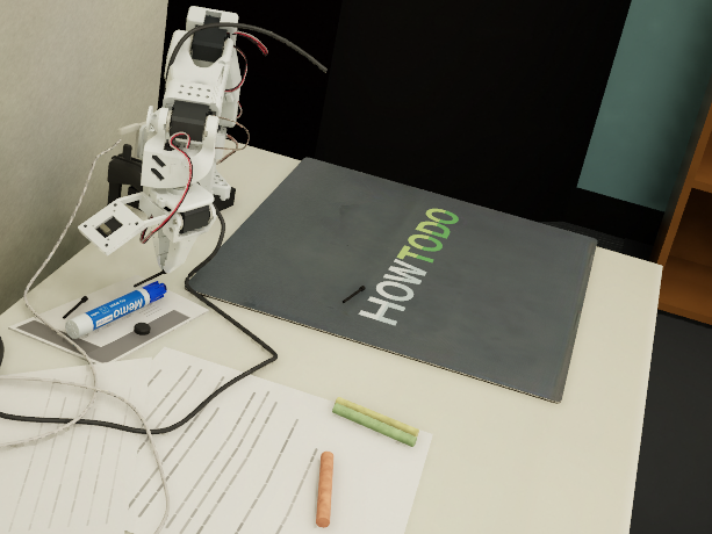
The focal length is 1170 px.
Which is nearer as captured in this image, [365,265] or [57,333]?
[57,333]

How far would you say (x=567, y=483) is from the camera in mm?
1025

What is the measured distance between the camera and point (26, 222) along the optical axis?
1356mm

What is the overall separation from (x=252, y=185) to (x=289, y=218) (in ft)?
0.33

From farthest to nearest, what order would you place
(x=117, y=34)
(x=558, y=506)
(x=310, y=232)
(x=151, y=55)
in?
(x=151, y=55) > (x=117, y=34) > (x=310, y=232) > (x=558, y=506)

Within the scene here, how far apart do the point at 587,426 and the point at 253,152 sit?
0.64 meters

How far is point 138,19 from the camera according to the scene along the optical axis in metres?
1.49

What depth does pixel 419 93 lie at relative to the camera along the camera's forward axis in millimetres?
2953

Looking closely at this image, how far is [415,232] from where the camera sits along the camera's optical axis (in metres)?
1.41

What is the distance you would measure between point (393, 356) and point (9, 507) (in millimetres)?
420

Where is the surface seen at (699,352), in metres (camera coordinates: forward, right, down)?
(2.808, 0.831, 0.206)

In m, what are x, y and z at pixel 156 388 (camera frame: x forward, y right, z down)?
(1.036, -0.177, 0.107)

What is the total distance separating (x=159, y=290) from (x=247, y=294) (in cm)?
9.6

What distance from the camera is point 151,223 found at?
1.07 m

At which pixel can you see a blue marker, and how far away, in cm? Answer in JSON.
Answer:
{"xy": [115, 311], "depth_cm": 110.7}

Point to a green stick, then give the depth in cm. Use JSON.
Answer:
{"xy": [350, 416], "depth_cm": 104.2}

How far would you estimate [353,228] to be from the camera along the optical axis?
138.9cm

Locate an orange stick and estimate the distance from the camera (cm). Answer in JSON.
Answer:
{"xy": [323, 482], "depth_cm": 94.7}

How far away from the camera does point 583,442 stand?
3.560 feet

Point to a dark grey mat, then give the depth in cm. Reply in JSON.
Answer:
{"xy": [448, 275], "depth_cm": 132.6}

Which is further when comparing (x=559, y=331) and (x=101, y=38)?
(x=101, y=38)

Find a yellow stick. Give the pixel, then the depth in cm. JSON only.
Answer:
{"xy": [385, 420], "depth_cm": 104.2}
